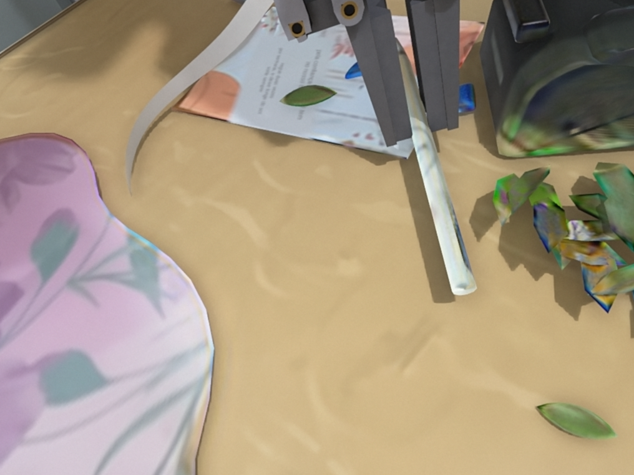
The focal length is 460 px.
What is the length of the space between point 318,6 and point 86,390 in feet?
0.565

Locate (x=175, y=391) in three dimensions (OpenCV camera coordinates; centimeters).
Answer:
(-5.5, 6.0, 17.3)

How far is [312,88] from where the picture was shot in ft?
0.852

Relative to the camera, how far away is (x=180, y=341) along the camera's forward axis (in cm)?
18.5

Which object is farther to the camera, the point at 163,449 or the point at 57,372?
the point at 57,372

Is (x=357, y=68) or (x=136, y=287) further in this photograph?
(x=357, y=68)

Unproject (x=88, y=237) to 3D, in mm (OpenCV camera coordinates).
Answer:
(-114, 0, 226)

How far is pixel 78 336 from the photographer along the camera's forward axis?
0.639 feet

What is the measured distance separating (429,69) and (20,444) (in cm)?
21.8

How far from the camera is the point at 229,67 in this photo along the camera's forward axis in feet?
0.958

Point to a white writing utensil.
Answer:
[459, 265]

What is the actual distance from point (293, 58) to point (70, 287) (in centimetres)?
18.2

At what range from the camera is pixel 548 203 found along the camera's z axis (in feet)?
0.582

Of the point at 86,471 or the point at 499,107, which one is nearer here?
the point at 86,471

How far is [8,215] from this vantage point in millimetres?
245

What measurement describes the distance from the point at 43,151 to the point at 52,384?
152 mm

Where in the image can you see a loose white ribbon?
(230,42)

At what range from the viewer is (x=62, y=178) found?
254 millimetres

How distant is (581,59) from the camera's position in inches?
6.86

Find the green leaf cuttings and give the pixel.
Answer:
(601,282)
